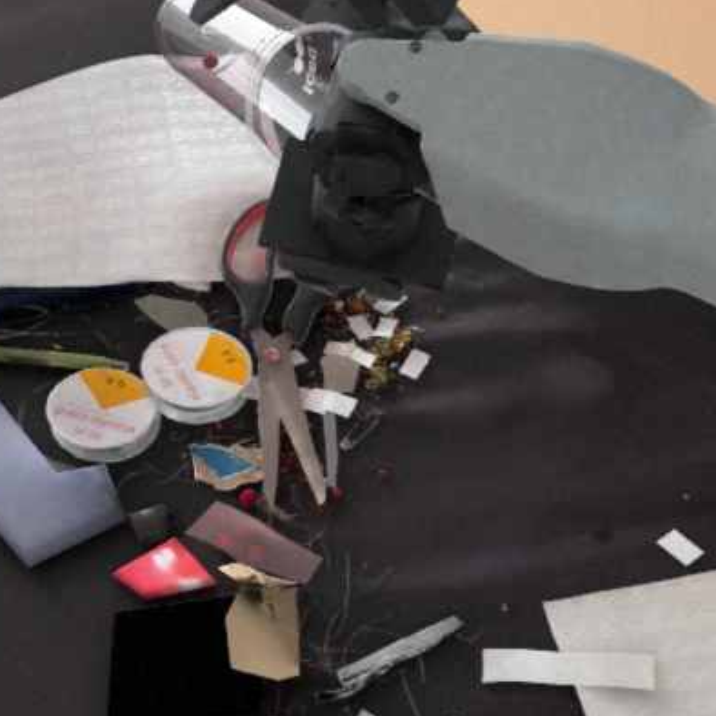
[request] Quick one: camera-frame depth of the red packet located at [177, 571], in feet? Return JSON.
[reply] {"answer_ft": 5.8}
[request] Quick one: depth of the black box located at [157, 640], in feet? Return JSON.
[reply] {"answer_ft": 5.6}
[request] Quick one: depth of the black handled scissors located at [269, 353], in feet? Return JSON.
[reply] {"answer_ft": 6.1}
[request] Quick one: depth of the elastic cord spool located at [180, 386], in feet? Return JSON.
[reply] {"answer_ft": 6.1}
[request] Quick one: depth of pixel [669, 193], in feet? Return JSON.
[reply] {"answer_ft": 4.9}
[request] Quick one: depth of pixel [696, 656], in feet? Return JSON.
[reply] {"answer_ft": 5.7}
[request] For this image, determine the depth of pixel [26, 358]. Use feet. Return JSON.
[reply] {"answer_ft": 6.1}
